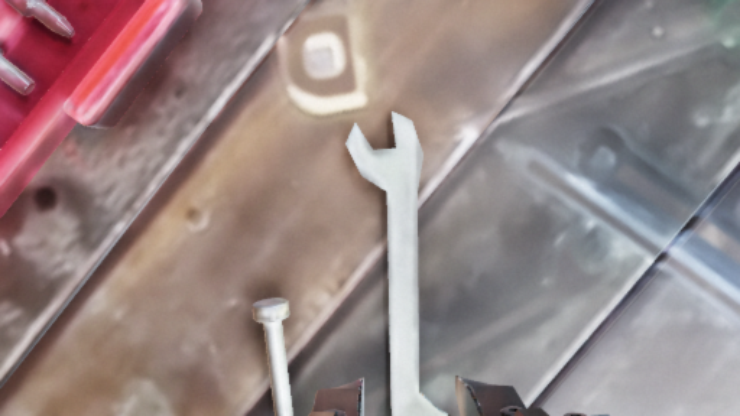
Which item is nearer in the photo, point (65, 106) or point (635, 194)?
point (65, 106)

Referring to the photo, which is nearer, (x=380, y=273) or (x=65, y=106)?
(x=65, y=106)

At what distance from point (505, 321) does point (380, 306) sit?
1.79 inches

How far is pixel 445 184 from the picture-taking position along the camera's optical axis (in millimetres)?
271

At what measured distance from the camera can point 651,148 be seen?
0.27 m

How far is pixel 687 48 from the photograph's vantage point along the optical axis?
10.54 inches

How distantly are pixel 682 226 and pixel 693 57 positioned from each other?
60mm

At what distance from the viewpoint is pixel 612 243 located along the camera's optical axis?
0.891ft

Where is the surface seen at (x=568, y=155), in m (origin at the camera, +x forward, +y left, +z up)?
(0.270, -0.071, 0.019)

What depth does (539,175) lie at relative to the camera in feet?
0.89

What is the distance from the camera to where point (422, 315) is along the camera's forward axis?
10.75 inches

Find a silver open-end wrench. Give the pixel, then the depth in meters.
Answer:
[398,171], 0.266 meters

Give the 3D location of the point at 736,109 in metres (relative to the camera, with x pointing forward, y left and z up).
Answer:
(0.269, -0.131, 0.035)

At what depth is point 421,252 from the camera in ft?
0.89

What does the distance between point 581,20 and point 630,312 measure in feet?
0.35

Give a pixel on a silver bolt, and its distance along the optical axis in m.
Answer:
(281, 383), 0.268 m

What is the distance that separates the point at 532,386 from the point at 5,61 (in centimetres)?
21.5

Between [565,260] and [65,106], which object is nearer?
[65,106]

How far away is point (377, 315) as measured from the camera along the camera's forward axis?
27.3cm
